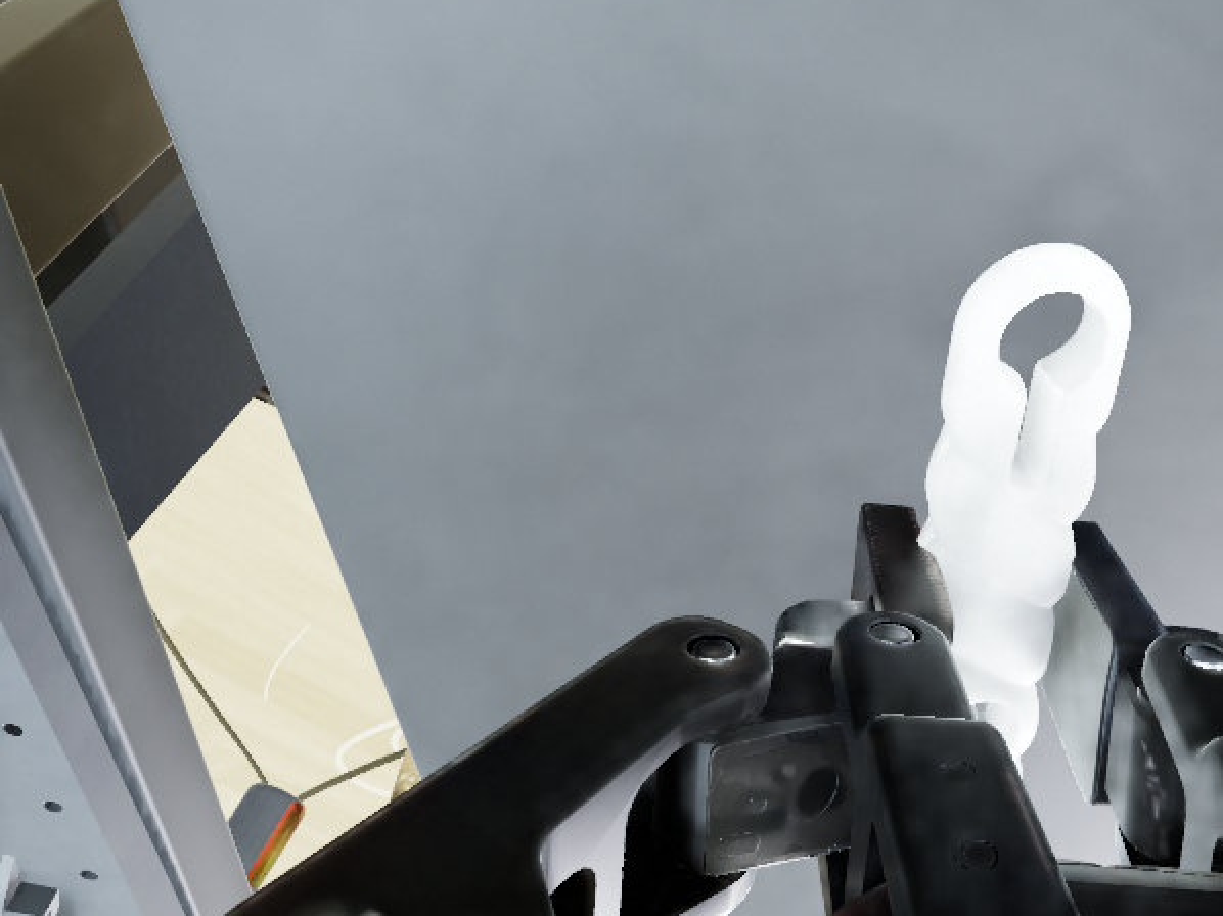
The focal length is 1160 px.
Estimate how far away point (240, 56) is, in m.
0.182
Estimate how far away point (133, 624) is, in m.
0.293
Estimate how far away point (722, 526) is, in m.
0.239
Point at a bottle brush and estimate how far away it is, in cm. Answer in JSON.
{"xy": [986, 540], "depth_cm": 14.4}
